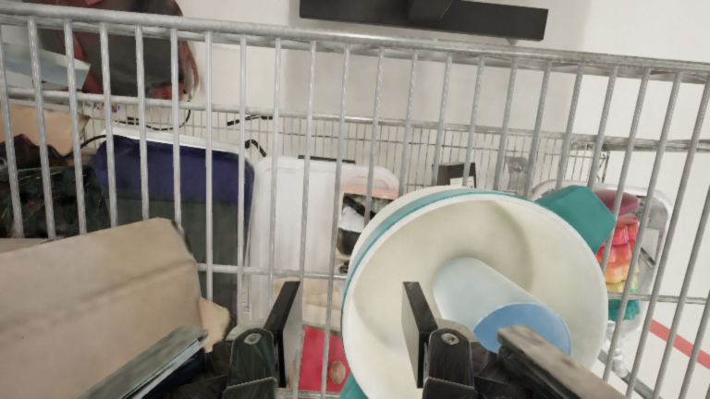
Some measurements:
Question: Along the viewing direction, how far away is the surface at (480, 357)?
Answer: 0.092 m

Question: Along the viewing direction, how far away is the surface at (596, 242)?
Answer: 0.144 m

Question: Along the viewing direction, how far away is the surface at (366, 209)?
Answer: 0.195 m

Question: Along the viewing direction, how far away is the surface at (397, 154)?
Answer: 0.898 m

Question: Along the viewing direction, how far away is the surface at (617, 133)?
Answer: 0.896 m

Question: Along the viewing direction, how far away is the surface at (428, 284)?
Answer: 0.201 m

